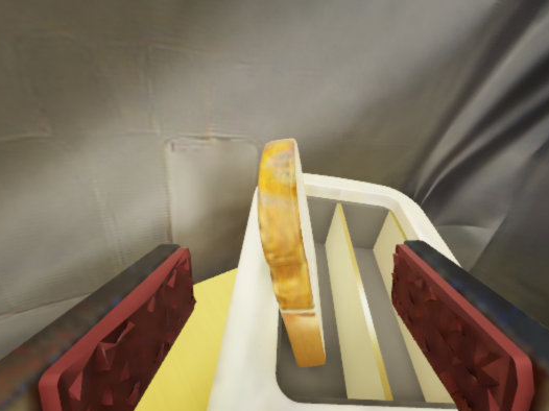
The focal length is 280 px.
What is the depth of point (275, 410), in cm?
8.6
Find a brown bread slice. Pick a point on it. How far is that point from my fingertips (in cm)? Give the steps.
Where the fingertips would meet: at (294, 276), depth ≈ 7.2 cm
Brown bread slice: at (296, 264), depth ≈ 11.1 cm
Forward = object depth - fingertip depth = 11.1 - 7.2 = 3.9 cm
Right of the fingertips ≈ -0.1 cm
Down from the fingertips ≈ 0.5 cm
Distance = √(forward² + right² + down²) = √(3.9² + (-0.1)² + 0.5²) = 3.9 cm
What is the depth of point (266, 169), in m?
0.116
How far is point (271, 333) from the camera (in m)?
0.106
